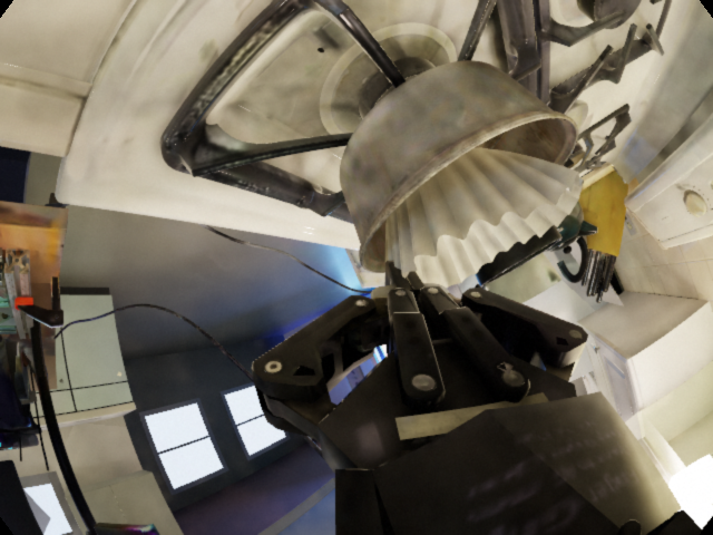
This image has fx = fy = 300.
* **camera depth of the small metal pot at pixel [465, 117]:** 10.6 cm.
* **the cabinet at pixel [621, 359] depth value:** 54.6 cm.
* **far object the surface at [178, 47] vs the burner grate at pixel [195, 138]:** The burner grate at pixel [195, 138].
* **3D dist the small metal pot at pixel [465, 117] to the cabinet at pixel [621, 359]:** 84.5 cm.
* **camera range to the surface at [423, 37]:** 15.6 cm.
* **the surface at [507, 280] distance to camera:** 63.5 cm.
